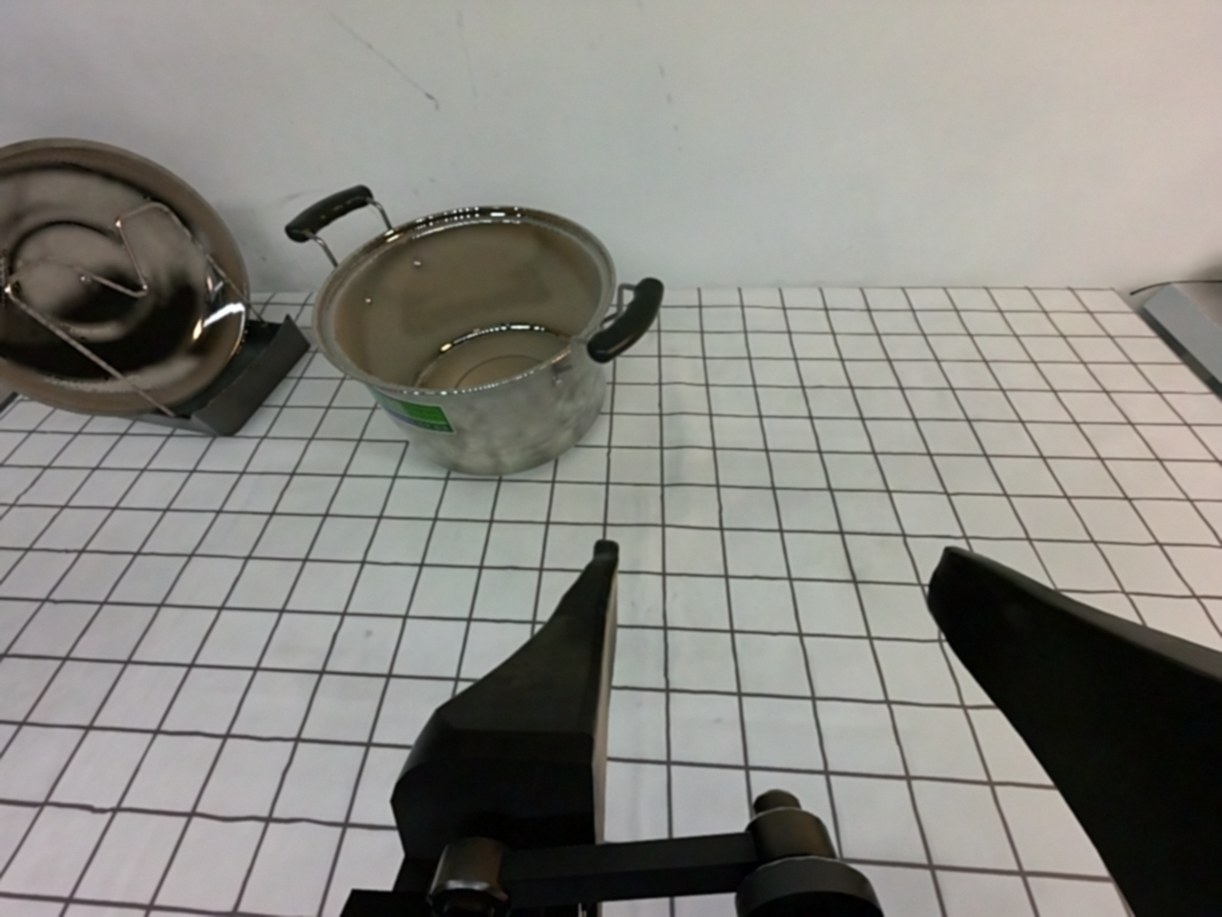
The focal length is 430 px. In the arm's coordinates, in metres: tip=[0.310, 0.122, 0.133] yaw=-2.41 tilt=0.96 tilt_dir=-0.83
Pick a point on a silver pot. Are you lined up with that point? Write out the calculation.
Silver pot: pixel (408, 318)
Spot straight below the gripper: (686, 672)
Offset right in the image ≈ -0.253 m
Offset up in the image ≈ 0.297 m
Image right, in the arm's axes = (cos(yaw), sin(yaw)) = (cos(-2.41), sin(-2.41)) = (-0.744, -0.668)
Image up, in the arm's axes = (-sin(yaw), cos(yaw)) = (0.668, -0.744)
Move = offset right × image right + offset up × image up = -0.253 × (-0.744, -0.668) + 0.297 × (0.668, -0.744) = (0.387, -0.052) m
Target = tip + move = (0.310, 0.122) + (0.387, -0.052) = (0.697, 0.070) m
Length of the move = √(0.387² + (-0.052)²) = 0.390 m
Lined up (within 0.02 m)? 0.390 ≥ 0.02, so no
